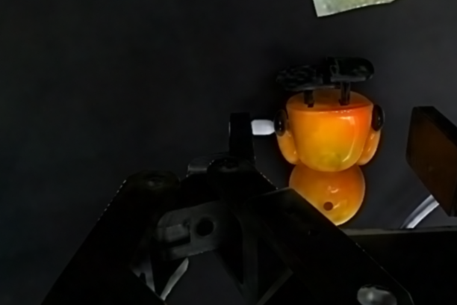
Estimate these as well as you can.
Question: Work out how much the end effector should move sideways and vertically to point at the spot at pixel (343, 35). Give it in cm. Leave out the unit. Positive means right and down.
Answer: (0.8, -2.9)

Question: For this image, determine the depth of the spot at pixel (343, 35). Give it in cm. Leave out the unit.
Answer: 17.8

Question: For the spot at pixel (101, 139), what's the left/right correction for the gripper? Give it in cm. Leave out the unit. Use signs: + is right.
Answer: -8.7

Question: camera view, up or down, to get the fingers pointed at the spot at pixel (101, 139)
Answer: down

